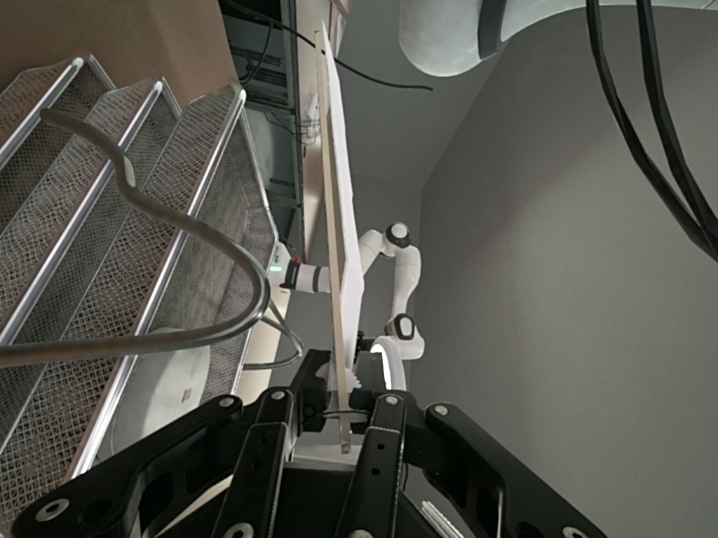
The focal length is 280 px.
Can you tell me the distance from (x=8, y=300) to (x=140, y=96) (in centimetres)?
16.9

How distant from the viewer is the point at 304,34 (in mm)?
1102

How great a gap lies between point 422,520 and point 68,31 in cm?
44.0

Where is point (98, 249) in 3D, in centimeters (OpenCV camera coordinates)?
(-23.9, -1.8, 25.7)

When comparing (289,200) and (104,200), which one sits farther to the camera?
(289,200)

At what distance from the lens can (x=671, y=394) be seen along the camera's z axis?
1.323 m

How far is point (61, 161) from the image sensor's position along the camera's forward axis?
7.91 inches

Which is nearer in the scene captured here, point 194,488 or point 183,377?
point 194,488

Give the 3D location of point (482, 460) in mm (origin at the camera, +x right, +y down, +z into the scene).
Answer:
(36, 57, 83)

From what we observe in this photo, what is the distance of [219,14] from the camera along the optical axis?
49.4cm

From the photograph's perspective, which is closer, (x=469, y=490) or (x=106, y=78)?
(x=469, y=490)

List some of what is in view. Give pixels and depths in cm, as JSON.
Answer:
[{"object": "beige clipboard", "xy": [336, 326], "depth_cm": 13.5}]

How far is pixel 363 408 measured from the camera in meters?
0.124

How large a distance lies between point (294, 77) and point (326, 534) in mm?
1402

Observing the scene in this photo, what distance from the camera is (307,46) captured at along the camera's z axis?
1.185 m

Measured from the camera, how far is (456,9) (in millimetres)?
247

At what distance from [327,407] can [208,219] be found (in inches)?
10.94

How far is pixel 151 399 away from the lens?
0.682ft
